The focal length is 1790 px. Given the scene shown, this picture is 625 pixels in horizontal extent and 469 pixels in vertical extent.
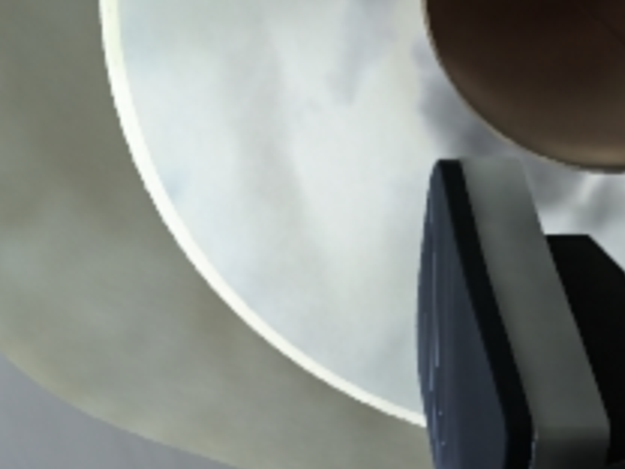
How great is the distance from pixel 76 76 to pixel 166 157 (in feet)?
0.423

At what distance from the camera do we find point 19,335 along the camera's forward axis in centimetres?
20.5

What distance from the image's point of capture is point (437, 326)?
139mm

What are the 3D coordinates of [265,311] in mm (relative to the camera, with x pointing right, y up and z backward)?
(-5, -8, -197)

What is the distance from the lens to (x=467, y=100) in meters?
0.193

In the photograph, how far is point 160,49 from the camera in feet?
0.611

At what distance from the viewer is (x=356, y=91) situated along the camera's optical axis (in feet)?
0.621

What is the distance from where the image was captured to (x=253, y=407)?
0.221m

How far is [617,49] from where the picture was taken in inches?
9.27

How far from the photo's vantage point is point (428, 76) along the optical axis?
0.190 metres

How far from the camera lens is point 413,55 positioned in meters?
0.189

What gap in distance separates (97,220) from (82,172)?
1.7 centimetres

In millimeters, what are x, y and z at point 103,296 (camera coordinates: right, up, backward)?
(-27, -8, -233)

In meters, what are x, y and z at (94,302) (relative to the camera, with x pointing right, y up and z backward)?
(-0.028, -0.009, -0.230)
